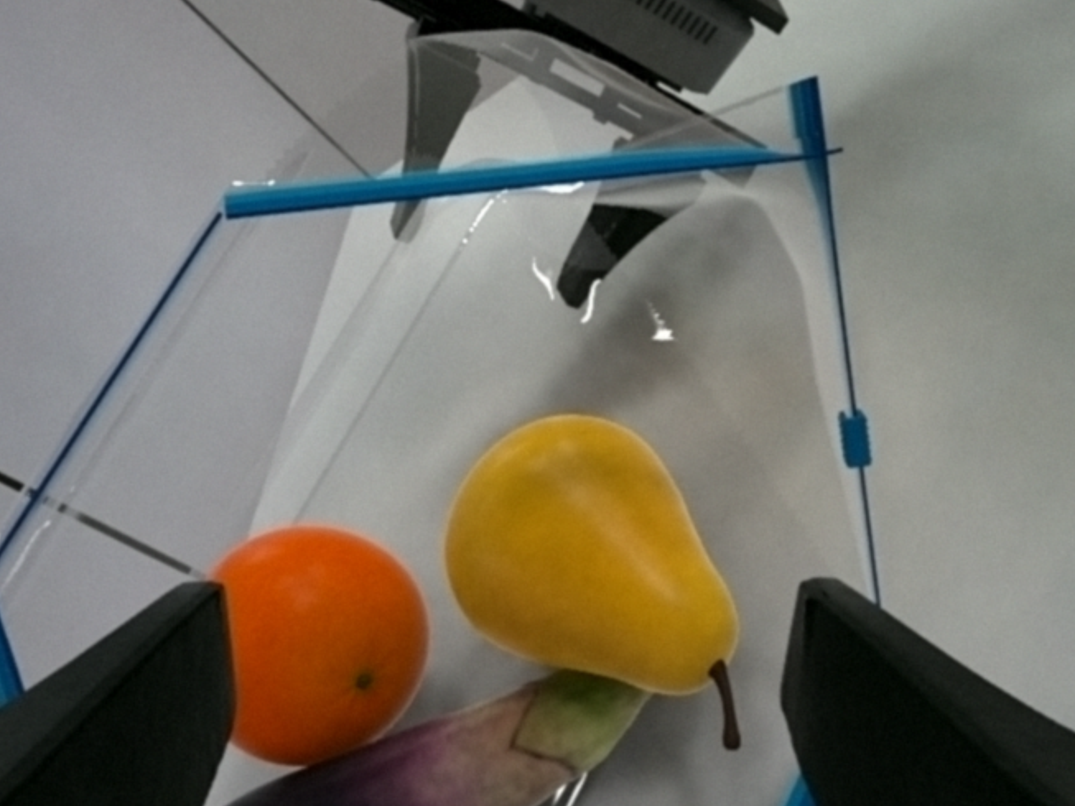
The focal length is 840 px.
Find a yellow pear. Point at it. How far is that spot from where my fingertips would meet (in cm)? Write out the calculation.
Where the fingertips would meet: pixel (518, 636), depth ~ 11.6 cm
Yellow pear: pixel (535, 540), depth ~ 21.1 cm
Forward = object depth - fingertip depth = 21.1 - 11.6 = 9.5 cm
Right of the fingertips ~ 0.0 cm
Down from the fingertips ~ -0.2 cm
Distance = sqrt(forward**2 + right**2 + down**2) = sqrt(9.5**2 + 0.0**2 + (-0.2)**2) = 9.5 cm
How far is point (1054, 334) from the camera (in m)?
0.241
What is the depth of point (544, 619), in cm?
21.4
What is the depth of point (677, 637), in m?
0.200
